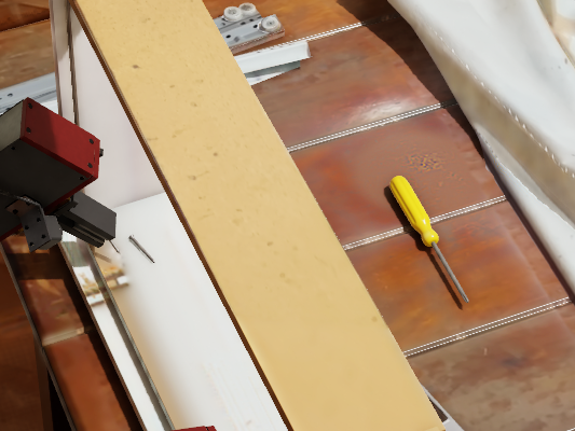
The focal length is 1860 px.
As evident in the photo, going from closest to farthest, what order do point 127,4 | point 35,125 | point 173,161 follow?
point 173,161
point 127,4
point 35,125

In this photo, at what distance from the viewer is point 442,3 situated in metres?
1.90

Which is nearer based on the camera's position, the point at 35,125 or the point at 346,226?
the point at 35,125

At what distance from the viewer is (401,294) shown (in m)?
1.73

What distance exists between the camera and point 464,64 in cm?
183.9

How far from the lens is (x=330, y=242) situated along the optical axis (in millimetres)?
1320

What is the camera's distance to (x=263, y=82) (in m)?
1.89

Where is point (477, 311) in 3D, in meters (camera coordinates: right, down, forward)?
(0.175, 0.089, 1.720)

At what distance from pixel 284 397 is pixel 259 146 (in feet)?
0.71

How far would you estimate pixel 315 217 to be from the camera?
1.33m

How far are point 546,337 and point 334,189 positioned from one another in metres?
0.26

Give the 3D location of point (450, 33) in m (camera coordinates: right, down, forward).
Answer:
(0.163, -0.182, 1.864)

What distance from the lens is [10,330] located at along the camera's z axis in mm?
2644

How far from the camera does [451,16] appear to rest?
1891 millimetres

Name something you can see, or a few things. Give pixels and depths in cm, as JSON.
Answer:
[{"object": "white drawer slide", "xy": [283, 55], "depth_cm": 188.2}, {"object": "grey drawer slides", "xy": [274, 26], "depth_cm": 191.2}, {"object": "yellow handled screwdriver", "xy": [414, 212], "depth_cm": 176.6}]

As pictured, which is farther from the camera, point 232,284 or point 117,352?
point 117,352

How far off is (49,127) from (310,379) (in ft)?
1.43

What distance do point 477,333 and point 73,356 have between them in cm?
36.8
